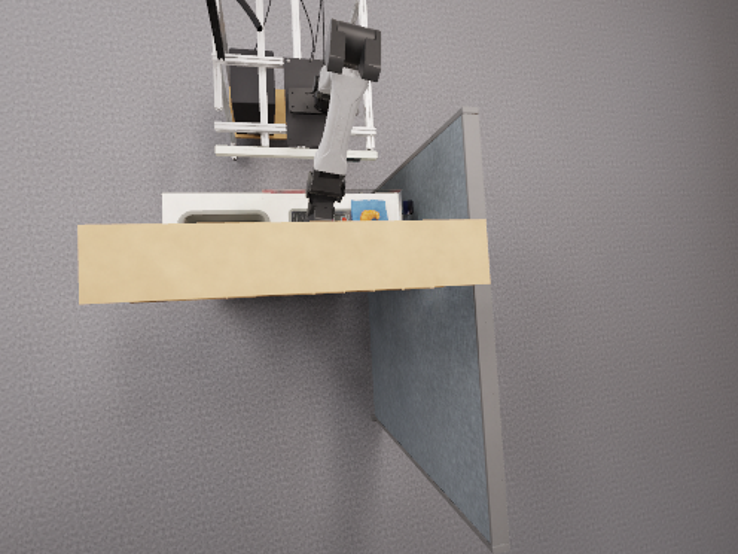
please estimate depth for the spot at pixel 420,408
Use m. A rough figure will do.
Around 1.2m.

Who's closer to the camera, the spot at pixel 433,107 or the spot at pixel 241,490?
The spot at pixel 241,490.

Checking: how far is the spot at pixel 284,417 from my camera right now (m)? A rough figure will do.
Around 1.5m.

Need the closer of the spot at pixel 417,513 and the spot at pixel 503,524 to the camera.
The spot at pixel 503,524.

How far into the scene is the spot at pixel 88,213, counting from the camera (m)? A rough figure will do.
Around 1.3m.

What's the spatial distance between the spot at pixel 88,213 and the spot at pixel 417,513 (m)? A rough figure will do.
Around 2.0m.

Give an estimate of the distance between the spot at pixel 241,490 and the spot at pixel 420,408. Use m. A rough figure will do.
Around 0.9m.

